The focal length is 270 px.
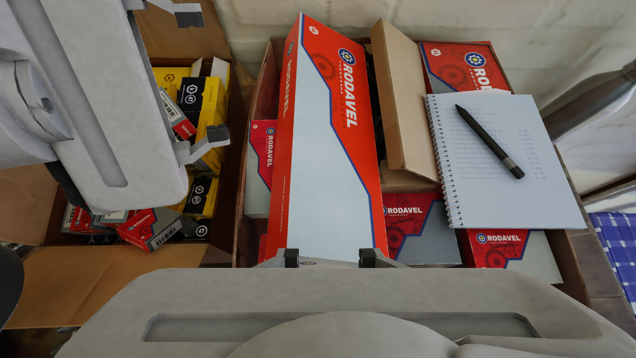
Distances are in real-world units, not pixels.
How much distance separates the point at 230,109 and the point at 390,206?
320 mm

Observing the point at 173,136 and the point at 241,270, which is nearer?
the point at 241,270

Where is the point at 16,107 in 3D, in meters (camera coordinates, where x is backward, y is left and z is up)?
(-0.161, 0.183, 0.043)

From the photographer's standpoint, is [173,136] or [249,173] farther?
[249,173]

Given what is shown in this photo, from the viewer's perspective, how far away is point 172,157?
0.223 metres

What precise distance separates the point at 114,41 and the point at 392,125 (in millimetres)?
284

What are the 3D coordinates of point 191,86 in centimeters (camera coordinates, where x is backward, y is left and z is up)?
(-44.0, 20.9, 15.2)

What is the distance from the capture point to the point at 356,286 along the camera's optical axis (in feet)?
0.402

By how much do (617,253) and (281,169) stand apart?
4.307ft

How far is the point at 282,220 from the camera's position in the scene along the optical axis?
265 millimetres

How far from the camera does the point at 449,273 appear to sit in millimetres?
134

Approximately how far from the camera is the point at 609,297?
0.572m

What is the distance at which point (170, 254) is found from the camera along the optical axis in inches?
14.08

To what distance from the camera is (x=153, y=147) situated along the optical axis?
0.212m

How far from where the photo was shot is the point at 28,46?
0.160 metres

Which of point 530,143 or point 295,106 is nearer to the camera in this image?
point 295,106

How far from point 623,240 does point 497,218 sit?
1.132 metres
